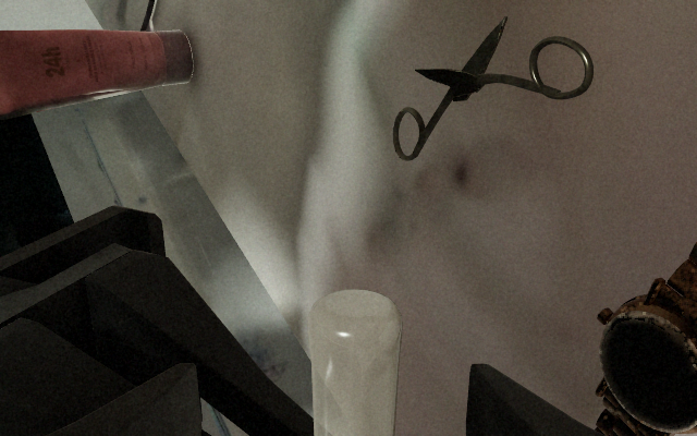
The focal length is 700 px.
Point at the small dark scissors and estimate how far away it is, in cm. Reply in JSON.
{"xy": [455, 77], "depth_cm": 25.2}
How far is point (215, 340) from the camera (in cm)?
15.0
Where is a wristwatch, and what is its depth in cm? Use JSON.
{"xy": [659, 368], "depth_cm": 19.3}
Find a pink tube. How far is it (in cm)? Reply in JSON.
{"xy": [38, 69], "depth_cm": 44.8}
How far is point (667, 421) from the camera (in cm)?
19.4
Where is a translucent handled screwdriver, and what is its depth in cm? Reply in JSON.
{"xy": [359, 371], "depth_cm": 10.8}
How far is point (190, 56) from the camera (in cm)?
48.5
